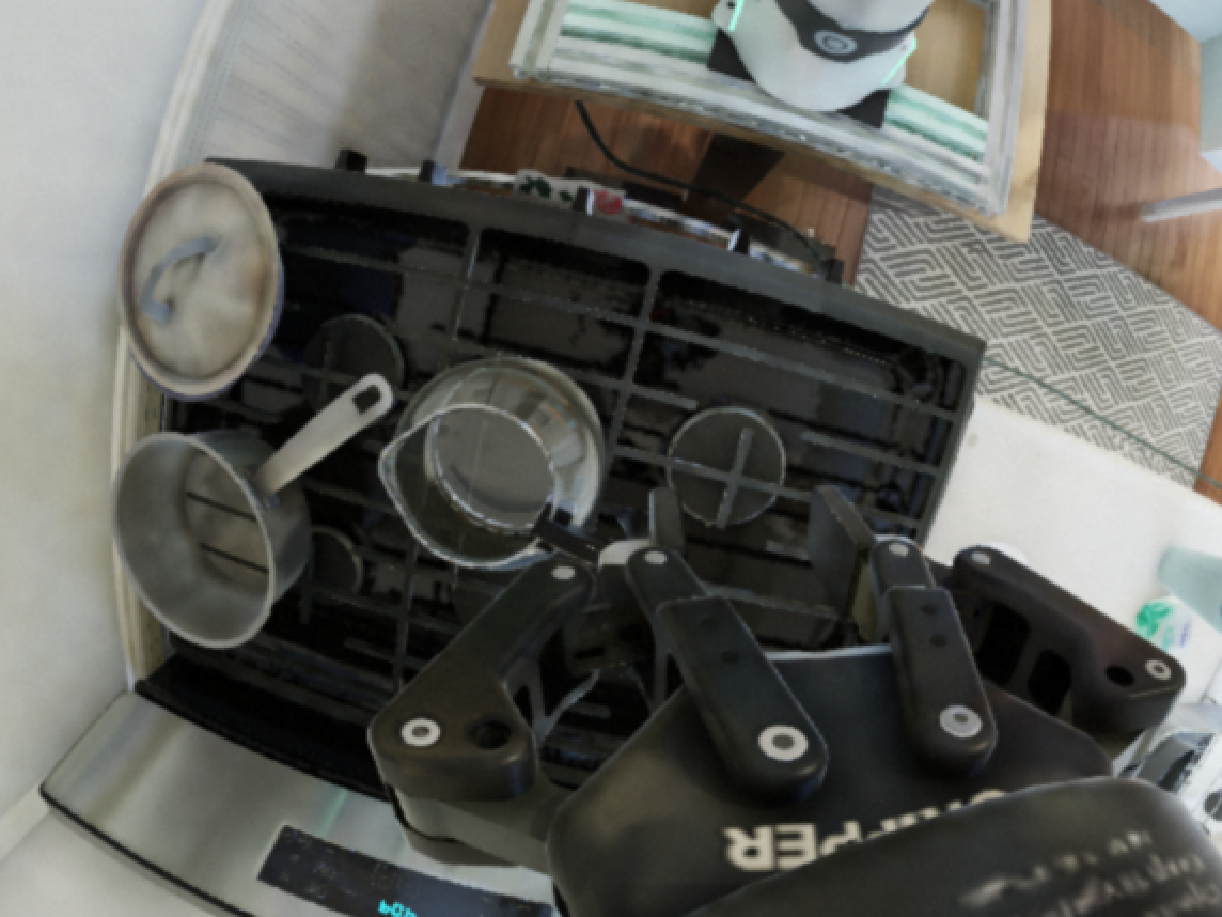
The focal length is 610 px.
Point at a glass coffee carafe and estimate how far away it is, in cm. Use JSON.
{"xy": [488, 430], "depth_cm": 48.3}
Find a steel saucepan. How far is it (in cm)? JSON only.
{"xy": [157, 514], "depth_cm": 46.4}
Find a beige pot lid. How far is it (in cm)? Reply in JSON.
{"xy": [212, 259], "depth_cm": 38.4}
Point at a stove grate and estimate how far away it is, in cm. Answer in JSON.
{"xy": [556, 219], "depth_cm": 45.5}
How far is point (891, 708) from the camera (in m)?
0.080
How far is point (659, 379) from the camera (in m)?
0.546
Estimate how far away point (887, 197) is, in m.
1.317
